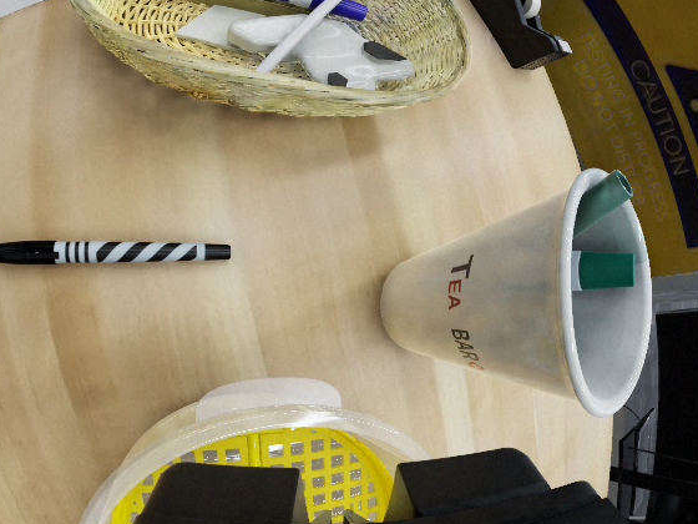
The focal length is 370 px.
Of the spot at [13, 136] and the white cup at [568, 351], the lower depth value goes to the white cup at [568, 351].
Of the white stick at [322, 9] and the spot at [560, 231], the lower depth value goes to the spot at [560, 231].
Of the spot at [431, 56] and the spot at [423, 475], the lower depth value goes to the spot at [423, 475].
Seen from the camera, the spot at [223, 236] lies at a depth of 0.180 metres.
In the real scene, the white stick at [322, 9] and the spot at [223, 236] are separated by 0.142 metres, point to point.
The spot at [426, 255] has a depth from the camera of 0.190 metres.
